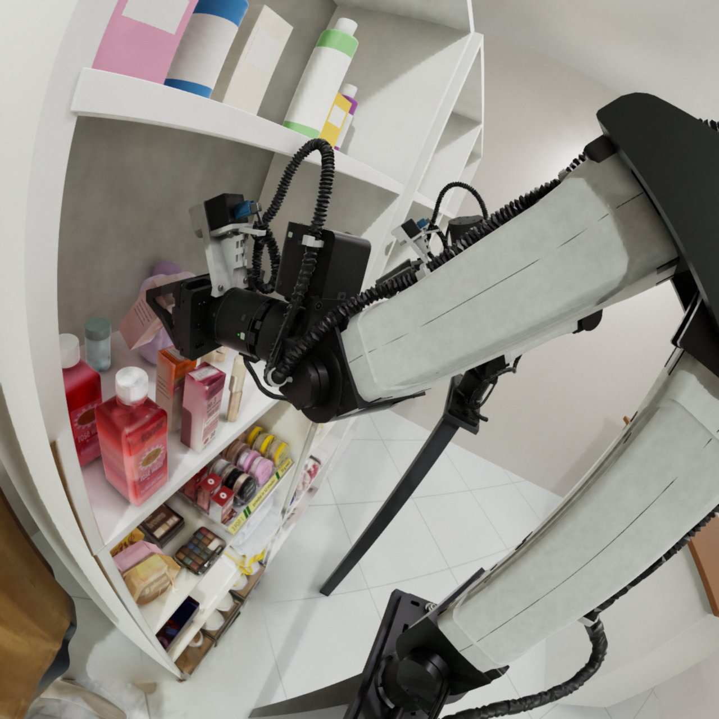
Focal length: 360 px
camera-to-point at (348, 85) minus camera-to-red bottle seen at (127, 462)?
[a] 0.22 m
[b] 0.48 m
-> a
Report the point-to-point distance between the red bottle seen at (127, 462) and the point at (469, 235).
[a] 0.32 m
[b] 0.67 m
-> a
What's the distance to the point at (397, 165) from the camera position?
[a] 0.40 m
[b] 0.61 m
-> b
